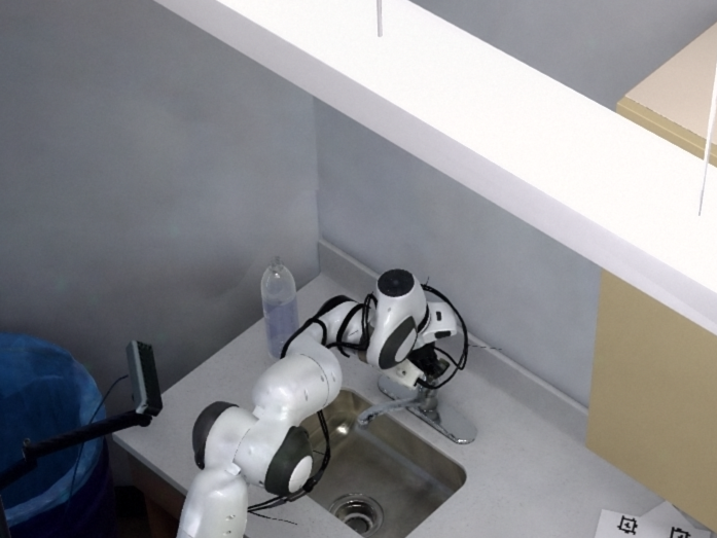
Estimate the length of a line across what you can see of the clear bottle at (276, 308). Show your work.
Physical size ≈ 7.0 cm
Opposite edges: (263, 310), (297, 306)
Apparent size = √((297 - 263)² + (310 - 306)²) = 34 px
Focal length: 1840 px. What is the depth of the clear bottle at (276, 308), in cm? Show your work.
Distance from the camera = focal length · physical size / apparent size = 1840 · 7.0 / 34 = 378.8 cm
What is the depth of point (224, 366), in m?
3.921
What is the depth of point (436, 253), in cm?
375.4
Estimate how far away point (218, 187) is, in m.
3.915
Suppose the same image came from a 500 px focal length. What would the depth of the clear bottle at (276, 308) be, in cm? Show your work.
Distance from the camera = focal length · physical size / apparent size = 500 · 7.0 / 34 = 102.9 cm
